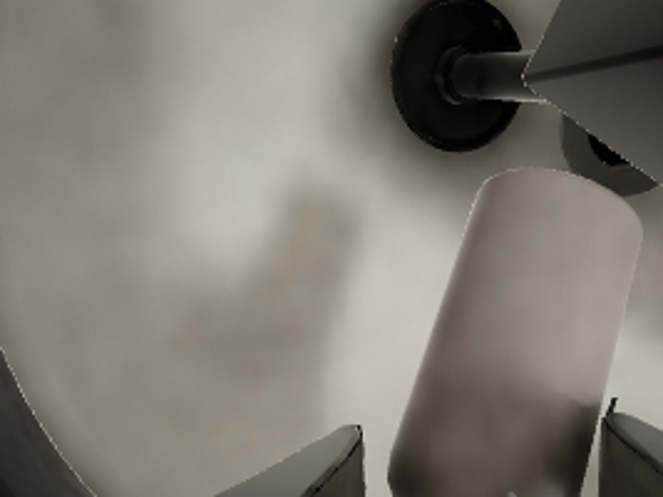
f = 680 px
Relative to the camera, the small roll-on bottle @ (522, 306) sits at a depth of 3.6 inches.
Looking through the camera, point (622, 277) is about 3.8 inches away.
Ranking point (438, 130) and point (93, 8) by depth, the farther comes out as point (438, 130).
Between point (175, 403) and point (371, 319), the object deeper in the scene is point (371, 319).
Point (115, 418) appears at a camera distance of 6.6 inches.
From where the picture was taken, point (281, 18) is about 8.4 inches away.
